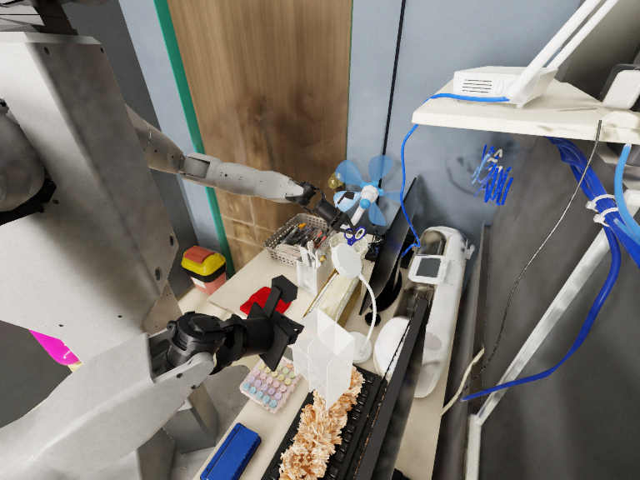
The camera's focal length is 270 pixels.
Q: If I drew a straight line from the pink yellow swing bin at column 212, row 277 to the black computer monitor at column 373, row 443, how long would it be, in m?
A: approximately 1.736 m
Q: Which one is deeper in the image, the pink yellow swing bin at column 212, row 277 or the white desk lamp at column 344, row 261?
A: the pink yellow swing bin
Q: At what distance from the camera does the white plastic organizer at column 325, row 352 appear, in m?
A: approximately 0.546 m
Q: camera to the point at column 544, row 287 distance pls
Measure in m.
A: approximately 0.372 m
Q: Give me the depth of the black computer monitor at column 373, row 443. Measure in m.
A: approximately 0.281 m
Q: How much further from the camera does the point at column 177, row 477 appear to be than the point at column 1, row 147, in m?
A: approximately 0.621 m
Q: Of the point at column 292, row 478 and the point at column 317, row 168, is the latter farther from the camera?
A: yes
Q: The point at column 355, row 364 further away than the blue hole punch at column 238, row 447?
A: yes
